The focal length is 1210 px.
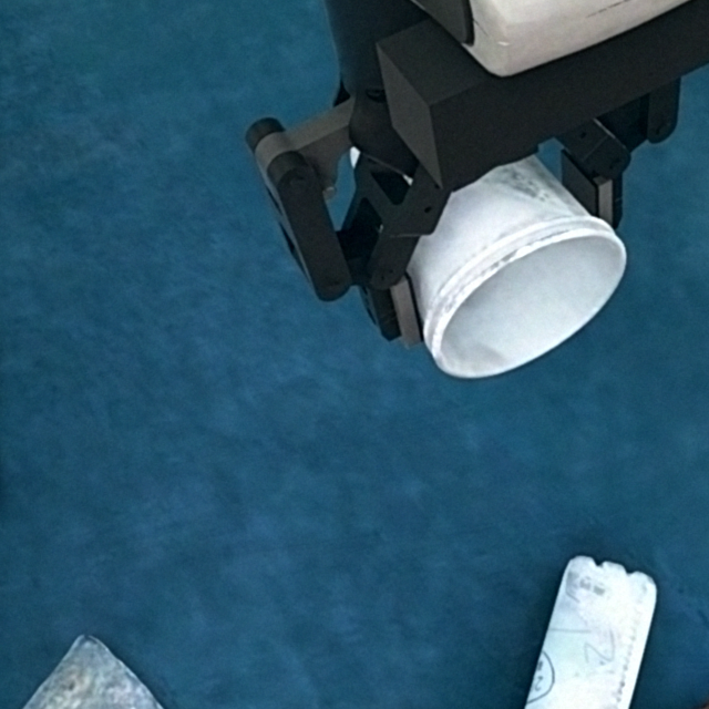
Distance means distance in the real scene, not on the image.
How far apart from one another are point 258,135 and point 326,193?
25mm

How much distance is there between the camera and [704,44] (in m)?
0.269

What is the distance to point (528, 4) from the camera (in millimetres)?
228

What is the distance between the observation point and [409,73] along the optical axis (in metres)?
0.252

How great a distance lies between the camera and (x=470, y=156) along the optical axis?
10.29 inches

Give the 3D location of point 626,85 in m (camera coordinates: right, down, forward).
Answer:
(0.061, -0.061, 0.267)

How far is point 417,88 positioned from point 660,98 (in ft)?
0.516

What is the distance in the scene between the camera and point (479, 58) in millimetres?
245

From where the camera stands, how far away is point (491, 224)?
0.384m

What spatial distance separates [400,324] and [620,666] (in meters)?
0.216

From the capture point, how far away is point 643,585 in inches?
21.29

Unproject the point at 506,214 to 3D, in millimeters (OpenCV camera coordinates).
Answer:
(49, -45, 385)

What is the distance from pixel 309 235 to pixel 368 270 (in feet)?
0.109

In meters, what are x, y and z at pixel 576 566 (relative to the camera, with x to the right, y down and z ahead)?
(0.102, 0.097, 0.552)

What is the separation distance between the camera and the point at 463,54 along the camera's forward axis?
25.3 cm

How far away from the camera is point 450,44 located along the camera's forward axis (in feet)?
0.839
